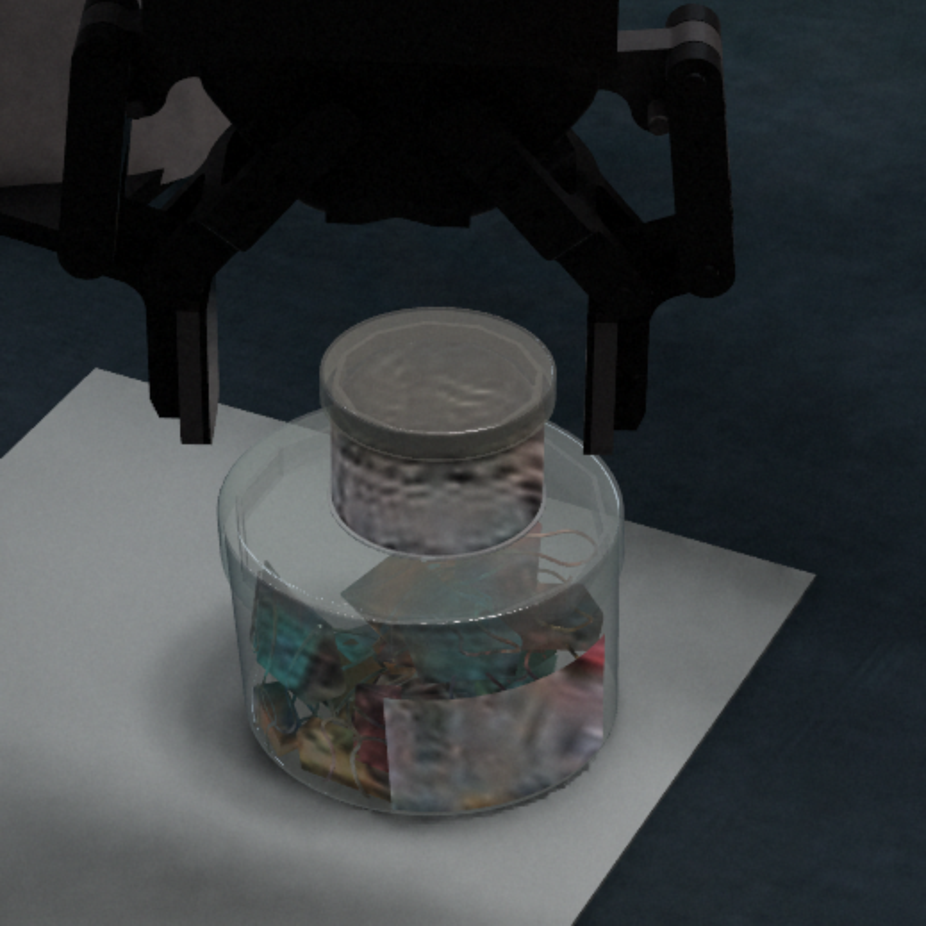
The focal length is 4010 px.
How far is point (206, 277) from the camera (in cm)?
86.8
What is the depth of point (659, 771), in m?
1.030
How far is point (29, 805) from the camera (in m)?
1.008
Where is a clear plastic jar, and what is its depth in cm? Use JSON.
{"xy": [512, 714], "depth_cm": 99.7}
